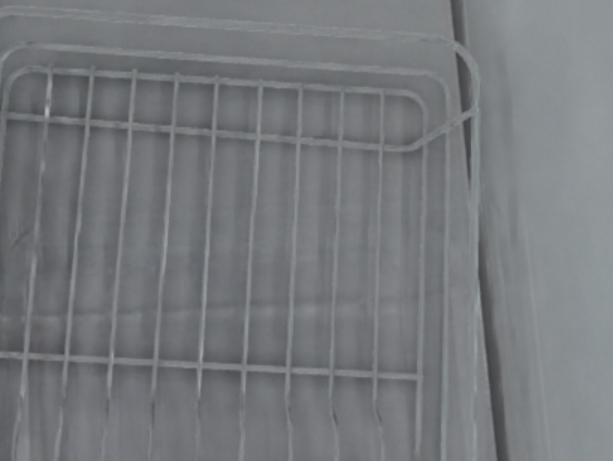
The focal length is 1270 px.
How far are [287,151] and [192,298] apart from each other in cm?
11.7

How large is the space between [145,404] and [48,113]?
19.3cm

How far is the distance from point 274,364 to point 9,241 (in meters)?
0.186

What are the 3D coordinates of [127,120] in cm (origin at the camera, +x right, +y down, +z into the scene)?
(-11.8, -7.2, 83.3)

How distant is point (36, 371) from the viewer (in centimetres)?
79.6

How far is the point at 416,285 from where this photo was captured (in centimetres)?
83.9

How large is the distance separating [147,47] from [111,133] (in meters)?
0.064

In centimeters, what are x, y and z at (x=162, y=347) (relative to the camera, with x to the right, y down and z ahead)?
(-9.2, 7.4, 80.9)

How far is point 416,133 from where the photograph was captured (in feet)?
2.813

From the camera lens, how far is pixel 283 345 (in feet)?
2.690

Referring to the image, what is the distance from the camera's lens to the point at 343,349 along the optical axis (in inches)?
32.46

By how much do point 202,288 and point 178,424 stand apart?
0.288 ft

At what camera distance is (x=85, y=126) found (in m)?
0.799

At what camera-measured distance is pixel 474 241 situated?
2.457 feet

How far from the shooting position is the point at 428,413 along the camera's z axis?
2.705 ft

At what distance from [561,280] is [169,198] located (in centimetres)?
24.8

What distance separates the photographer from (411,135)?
0.857 metres

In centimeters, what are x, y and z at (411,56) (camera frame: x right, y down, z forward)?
(7.2, -11.9, 86.7)
